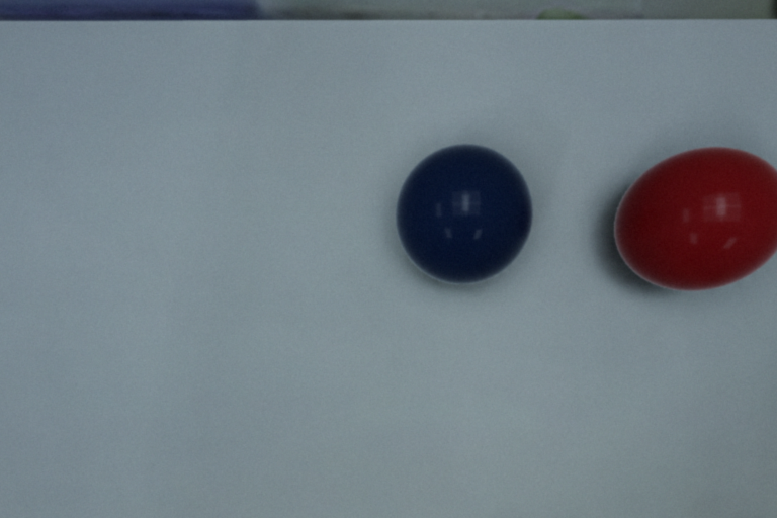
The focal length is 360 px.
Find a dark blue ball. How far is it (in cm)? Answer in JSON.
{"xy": [465, 205], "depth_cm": 7.4}
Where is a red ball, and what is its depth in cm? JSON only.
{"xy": [711, 242], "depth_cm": 7.5}
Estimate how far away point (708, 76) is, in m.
0.107
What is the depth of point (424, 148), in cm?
11.0
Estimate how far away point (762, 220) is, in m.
0.072
